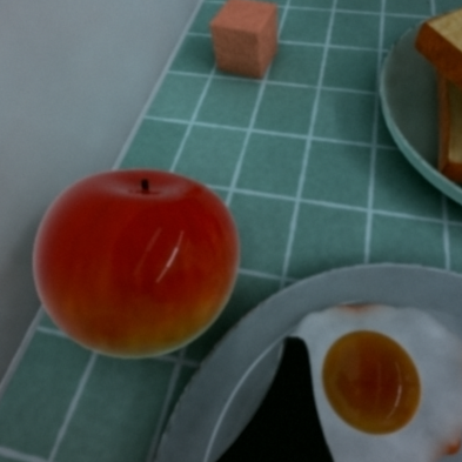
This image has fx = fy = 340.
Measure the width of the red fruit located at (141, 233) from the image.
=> approximately 2.6 inches
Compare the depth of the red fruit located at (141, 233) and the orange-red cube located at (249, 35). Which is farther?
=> the orange-red cube
